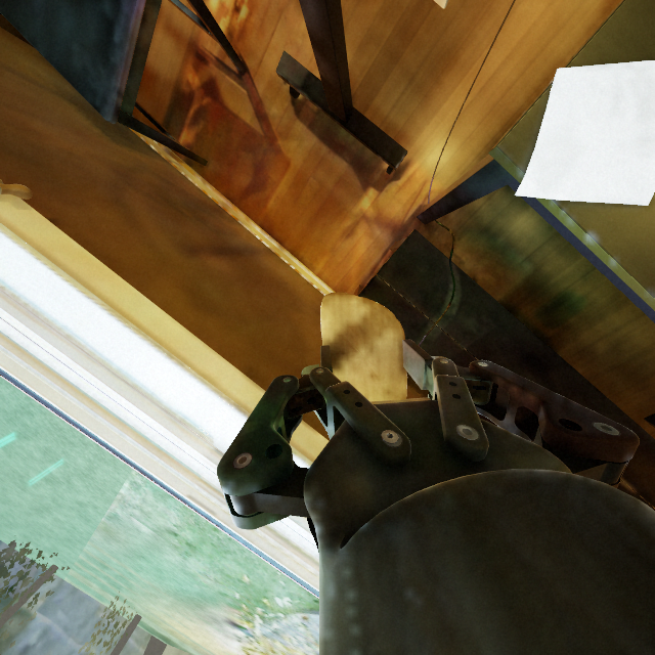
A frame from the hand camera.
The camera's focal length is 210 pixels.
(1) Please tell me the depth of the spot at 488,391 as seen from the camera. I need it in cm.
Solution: The depth is 11.2 centimeters.
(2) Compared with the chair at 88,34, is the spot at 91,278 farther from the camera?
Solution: No.
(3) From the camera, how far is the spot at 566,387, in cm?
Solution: I'd estimate 71.6 centimeters.
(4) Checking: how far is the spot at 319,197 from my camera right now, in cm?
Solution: That's 106.0 centimeters.
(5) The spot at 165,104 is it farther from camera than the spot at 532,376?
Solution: Yes.
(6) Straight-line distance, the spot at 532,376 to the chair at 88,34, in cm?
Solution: roughly 177.0 centimeters
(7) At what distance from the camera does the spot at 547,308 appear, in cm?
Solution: Depth: 104.3 centimeters.
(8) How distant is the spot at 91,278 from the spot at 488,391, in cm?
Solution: Best guess: 49.5 centimeters.
